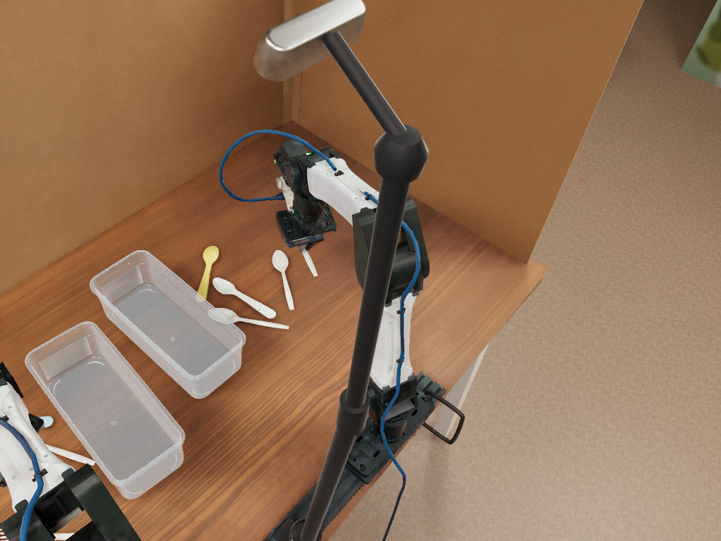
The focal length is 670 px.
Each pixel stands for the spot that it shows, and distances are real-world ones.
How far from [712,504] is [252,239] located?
1589 mm

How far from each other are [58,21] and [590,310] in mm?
1968

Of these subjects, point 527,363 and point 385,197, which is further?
point 527,363

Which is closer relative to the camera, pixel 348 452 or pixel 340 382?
pixel 348 452

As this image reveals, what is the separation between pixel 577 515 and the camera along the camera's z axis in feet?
6.368

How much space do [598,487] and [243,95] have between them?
1513 millimetres

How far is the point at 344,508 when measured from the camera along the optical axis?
1.144 metres

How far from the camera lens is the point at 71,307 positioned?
135.3 centimetres

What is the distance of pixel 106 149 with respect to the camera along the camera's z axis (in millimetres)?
1363

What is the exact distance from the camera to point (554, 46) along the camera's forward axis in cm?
119.5

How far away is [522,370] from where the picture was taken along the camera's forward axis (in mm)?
2245

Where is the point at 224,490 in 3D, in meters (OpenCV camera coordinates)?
(-0.232, 0.376, 1.144)

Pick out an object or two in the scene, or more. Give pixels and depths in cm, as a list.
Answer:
- white spoon (220, 282): 142.1 cm
- cream yellow spoon (208, 255): 145.7 cm

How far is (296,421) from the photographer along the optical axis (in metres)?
1.240

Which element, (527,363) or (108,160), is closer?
(108,160)

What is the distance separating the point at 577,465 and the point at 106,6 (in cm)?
176.2

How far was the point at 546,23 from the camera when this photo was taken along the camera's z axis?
118.0 centimetres

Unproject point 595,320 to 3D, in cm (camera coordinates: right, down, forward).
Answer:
(84.8, 17.9, 241.5)
